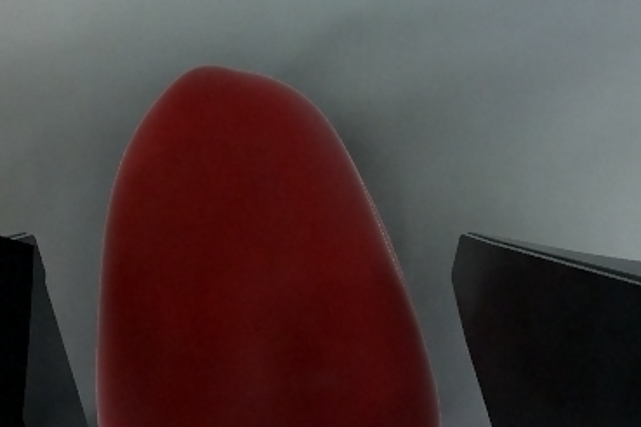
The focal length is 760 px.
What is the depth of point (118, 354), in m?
0.12
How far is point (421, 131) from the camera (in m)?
0.17
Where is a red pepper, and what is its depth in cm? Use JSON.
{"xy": [292, 353], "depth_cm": 11.6}
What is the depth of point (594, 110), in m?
0.16
